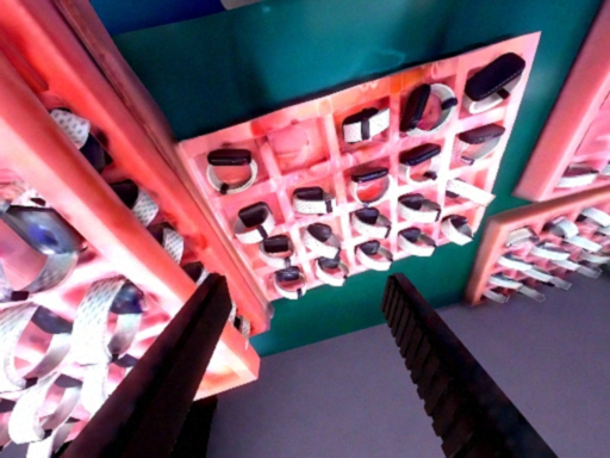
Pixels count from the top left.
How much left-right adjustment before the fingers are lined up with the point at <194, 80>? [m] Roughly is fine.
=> 0.13 m to the left
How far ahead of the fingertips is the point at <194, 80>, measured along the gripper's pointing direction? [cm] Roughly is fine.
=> 21 cm
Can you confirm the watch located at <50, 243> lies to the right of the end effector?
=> no
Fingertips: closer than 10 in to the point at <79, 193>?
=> yes
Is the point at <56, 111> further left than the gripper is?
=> yes
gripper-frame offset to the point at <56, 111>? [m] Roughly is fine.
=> 0.19 m to the left, 0.08 m up and 0.09 m forward
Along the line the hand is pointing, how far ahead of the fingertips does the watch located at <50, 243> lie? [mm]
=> 45 mm
